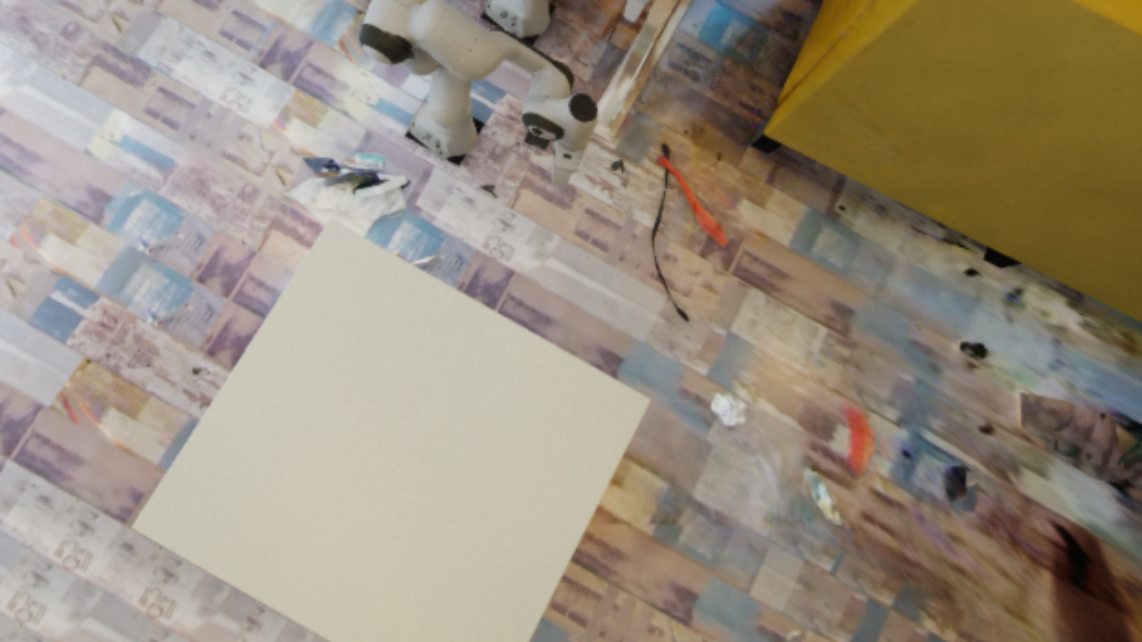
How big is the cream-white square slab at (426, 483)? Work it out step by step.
True span ≈ 62.9 cm
Edges: (231, 372), (567, 564)
Span in pixels = √((567 - 231)² + (564 - 372)²) = 387 px
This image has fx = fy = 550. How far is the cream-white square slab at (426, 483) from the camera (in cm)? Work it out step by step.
Distance from the camera = focal length × true span / span in pixels = 550 × 62.9 / 387 = 89.4 cm
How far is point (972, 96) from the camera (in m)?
1.29
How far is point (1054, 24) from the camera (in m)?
1.06
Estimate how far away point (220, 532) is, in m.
0.86
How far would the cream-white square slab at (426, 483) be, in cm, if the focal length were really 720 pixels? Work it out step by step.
Distance from the camera = focal length × true span / span in pixels = 720 × 62.9 / 387 = 117.0 cm
